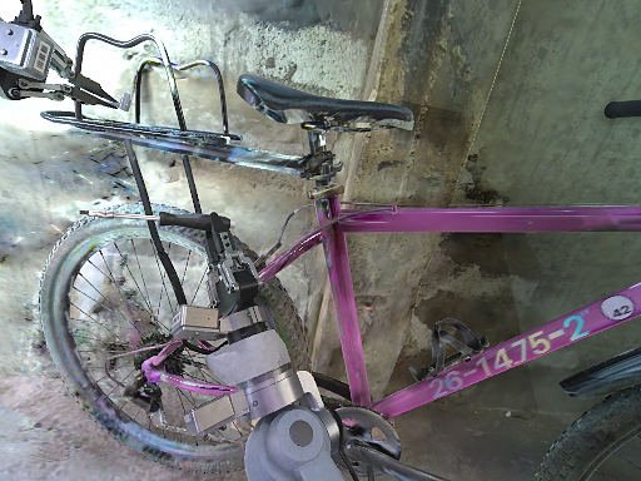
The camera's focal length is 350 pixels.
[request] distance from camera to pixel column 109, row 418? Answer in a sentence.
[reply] Pixel column 109, row 418 has a depth from the camera of 33.0 inches.
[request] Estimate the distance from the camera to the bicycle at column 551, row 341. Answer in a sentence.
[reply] The depth at the bicycle at column 551, row 341 is 20.8 inches.
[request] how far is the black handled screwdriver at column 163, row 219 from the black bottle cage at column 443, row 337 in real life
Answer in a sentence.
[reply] The vector from the black bottle cage at column 443, row 337 to the black handled screwdriver at column 163, row 219 has a length of 17.8 inches.
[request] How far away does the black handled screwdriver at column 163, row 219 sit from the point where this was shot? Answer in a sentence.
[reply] The distance between the lens and the black handled screwdriver at column 163, row 219 is 16.7 inches.
